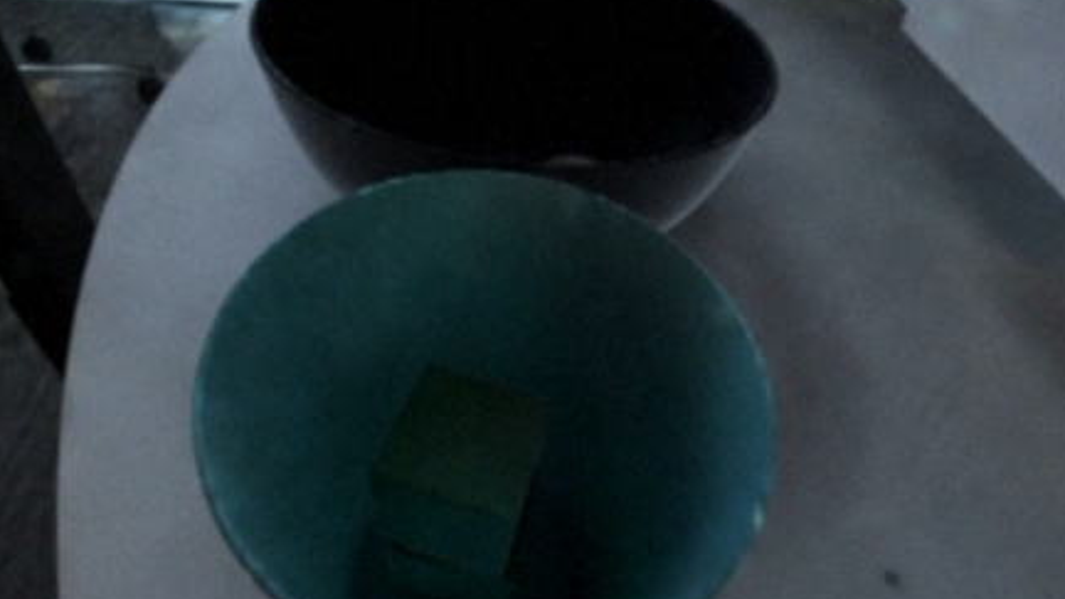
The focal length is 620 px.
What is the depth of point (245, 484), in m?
0.083
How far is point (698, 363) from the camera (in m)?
0.104
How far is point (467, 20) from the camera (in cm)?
27.7
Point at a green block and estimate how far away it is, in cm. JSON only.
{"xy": [435, 474], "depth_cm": 10.3}
